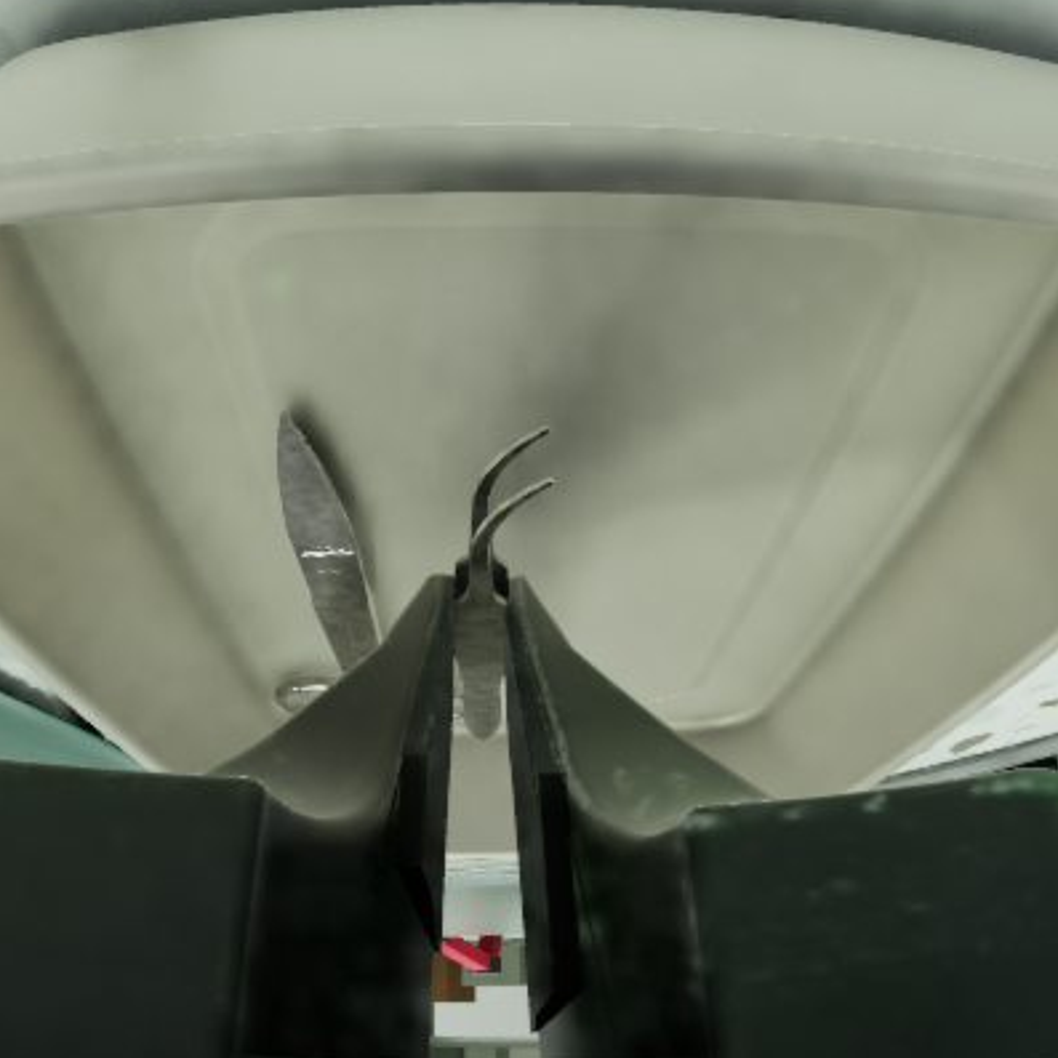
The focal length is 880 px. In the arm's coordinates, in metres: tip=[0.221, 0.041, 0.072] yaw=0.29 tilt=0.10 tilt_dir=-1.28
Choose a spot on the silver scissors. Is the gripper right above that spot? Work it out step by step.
Silver scissors: pixel (345, 614)
Spot straight below the gripper: (480, 497)
Gap right in the image ~ -0.029 m
Gap up in the image ~ -0.036 m
Image right, in the arm's axes = (cos(yaw), sin(yaw)) = (cos(0.29), sin(0.29)) = (0.958, 0.286)
Image up, in the arm's axes = (-sin(yaw), cos(yaw)) = (-0.286, 0.958)
Move = gap right * image right + gap up * image up = -0.029 * (0.958, 0.286) + (-0.036) * (-0.286, 0.958) = (-0.017, -0.043) m
Target = tip + move = (0.221, 0.041) + (-0.017, -0.043) = (0.204, -0.002) m
Distance to move = sqrt((-0.017)**2 + (-0.043)**2) = 0.046 m
Lined up (within 0.02 m)? 0.046 >= 0.02, so no
